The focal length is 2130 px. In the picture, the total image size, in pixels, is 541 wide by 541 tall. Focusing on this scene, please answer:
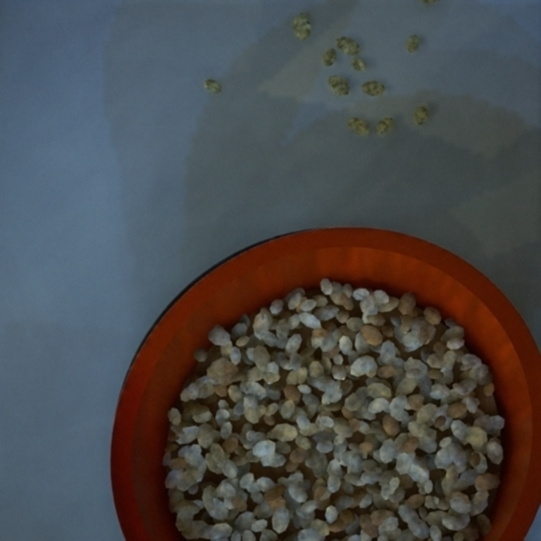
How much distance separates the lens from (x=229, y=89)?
2.136 feet

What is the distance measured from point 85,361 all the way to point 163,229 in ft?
0.151

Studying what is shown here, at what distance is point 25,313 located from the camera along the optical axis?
638mm

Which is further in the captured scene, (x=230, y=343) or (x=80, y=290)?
(x=80, y=290)

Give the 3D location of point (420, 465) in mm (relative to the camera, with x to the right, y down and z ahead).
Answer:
(40, 52, 567)

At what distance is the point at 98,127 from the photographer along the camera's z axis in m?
0.650

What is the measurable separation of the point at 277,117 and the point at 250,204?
2.9 cm

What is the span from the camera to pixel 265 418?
1.884 feet

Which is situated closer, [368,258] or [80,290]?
[368,258]

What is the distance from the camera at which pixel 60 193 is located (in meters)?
0.646

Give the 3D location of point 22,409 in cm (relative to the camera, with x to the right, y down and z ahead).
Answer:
(-7.3, 4.1, 63.1)

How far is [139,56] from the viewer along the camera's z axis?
2.149ft

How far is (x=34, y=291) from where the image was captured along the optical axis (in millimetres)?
639

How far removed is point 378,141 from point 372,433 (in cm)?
11.0

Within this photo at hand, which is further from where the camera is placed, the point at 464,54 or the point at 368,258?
the point at 464,54

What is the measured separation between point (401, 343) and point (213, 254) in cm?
8.2

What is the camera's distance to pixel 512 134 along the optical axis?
0.645 metres

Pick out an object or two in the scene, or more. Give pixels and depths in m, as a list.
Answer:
- oats [350, 370]: 0.578 m
